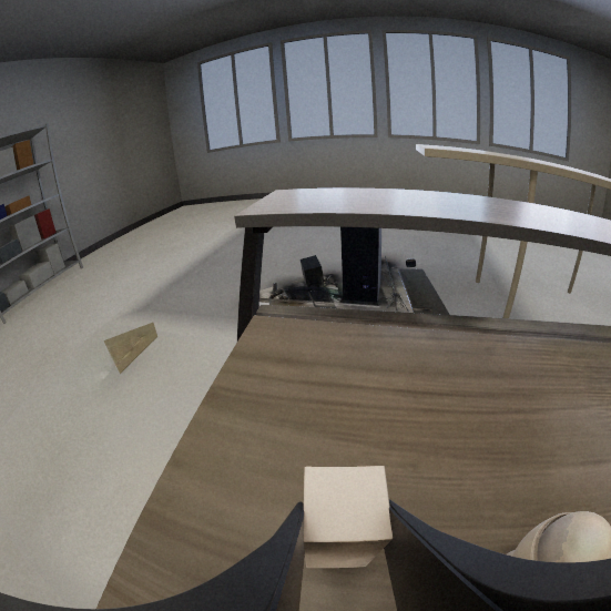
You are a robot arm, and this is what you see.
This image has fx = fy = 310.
Of the spot at [475, 419] and the spot at [227, 561], the one farther from the camera is the spot at [475, 419].
From the viewpoint of this photo, the spot at [281, 441] is 9 inches away.
Measured from the camera, the farther of the spot at [467, 517] and the spot at [337, 489] is the spot at [467, 517].
The z-distance from the camera to the spot at [246, 529] is 6 inches.
The distance between the camera and the spot at [312, 408] comes out to 10 inches.
